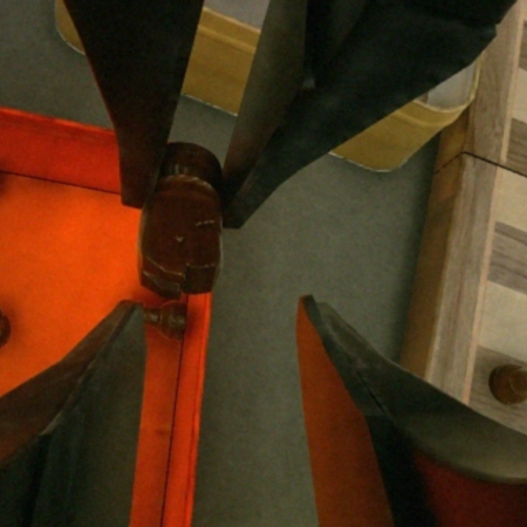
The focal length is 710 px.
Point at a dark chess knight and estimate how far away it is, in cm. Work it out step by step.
Location: (183, 188)
Endpoints: (140, 220), (222, 220)
Apparent size = 222 - 140 = 82 px
True size ≈ 1.8 cm
Depth = focal length × true size / apparent size = 710 × 1.8 / 82 = 15.6 cm
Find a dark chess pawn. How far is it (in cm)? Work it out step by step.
Location: (173, 317)
Endpoints: (162, 303), (162, 336)
Apparent size = 336 - 303 = 33 px
True size ≈ 1.3 cm
Depth = focal length × true size / apparent size = 710 × 1.3 / 33 = 28.0 cm
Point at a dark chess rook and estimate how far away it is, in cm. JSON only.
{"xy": [501, 380], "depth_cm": 28.8}
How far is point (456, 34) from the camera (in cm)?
10.9
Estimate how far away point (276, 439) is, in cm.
29.3
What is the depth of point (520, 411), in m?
0.296
